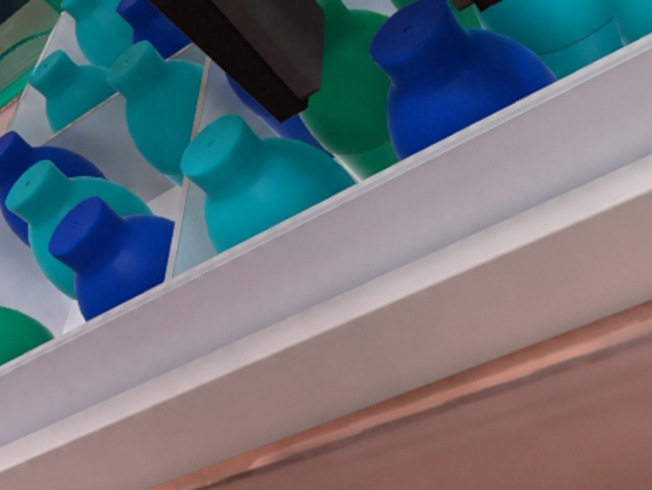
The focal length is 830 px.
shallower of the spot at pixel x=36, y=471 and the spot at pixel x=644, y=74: The spot at pixel x=644, y=74
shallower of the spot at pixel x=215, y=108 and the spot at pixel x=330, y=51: The spot at pixel x=330, y=51
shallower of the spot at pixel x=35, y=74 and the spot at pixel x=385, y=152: The spot at pixel x=385, y=152
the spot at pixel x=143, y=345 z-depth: 133 millimetres
